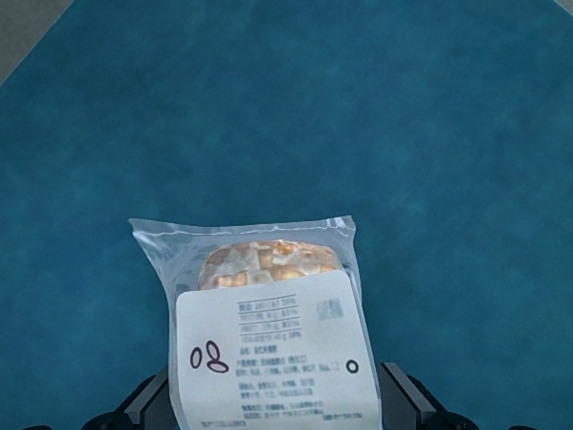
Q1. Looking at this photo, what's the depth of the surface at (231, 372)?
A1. 9.1 cm.

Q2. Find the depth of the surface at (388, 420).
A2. 10.6 cm.

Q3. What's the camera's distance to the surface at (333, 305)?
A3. 9.5 cm.

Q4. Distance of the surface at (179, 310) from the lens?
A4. 9.6 cm.

